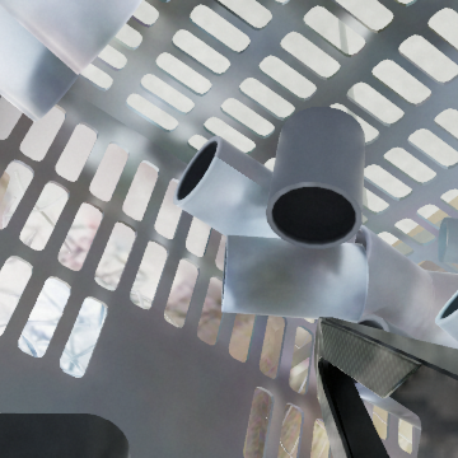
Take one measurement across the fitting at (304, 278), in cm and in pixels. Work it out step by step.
Real span ~ 6.6 cm
Opposite edges: (222, 273), (367, 283)
Apparent span = sqrt((367 - 222)**2 + (283 - 273)**2) = 145 px
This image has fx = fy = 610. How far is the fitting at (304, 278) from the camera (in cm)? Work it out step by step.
Depth = focal length * real span / apparent span = 610 * 6.6 / 145 = 27.8 cm
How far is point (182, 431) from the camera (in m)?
0.266
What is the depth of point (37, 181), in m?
0.284
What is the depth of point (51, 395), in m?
0.244
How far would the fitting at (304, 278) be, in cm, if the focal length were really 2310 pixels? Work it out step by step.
Depth = focal length * real span / apparent span = 2310 * 6.6 / 145 = 105.1 cm
